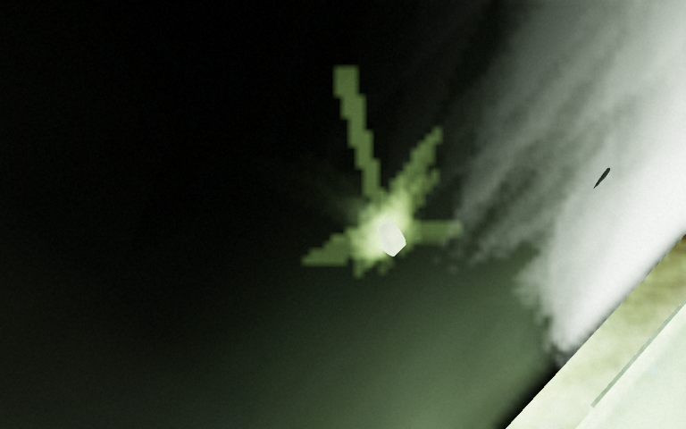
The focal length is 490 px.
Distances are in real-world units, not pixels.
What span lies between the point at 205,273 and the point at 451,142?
0.412 feet

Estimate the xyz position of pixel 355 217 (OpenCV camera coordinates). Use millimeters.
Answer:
(5, 1, 208)

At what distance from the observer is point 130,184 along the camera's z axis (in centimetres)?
12.7

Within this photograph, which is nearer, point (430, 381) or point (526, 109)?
point (526, 109)

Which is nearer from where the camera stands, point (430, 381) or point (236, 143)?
point (236, 143)

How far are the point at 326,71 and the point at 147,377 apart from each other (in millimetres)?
126

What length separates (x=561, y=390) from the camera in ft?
4.227

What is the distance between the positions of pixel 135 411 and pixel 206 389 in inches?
1.24

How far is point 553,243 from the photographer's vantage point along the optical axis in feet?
1.522

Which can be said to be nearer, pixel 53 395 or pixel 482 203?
pixel 53 395

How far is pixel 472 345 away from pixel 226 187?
39.5cm

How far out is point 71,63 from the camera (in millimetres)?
102

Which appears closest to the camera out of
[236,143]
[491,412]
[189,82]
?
[189,82]

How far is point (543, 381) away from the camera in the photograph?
1.189m

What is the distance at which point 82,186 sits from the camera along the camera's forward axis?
119 mm

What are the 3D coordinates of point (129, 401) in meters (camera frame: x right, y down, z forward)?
(-0.078, 0.068, 0.179)

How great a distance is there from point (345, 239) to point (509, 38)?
0.111 metres

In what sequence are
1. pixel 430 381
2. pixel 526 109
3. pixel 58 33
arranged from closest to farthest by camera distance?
pixel 58 33 < pixel 526 109 < pixel 430 381

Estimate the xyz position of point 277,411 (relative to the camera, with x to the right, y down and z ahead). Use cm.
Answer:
(-3.6, 10.8, 26.9)

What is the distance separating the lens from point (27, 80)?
98 millimetres

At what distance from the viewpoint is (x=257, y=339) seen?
212 millimetres

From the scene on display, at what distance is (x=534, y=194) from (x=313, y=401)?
205 millimetres

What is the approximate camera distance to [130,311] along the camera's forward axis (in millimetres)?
153
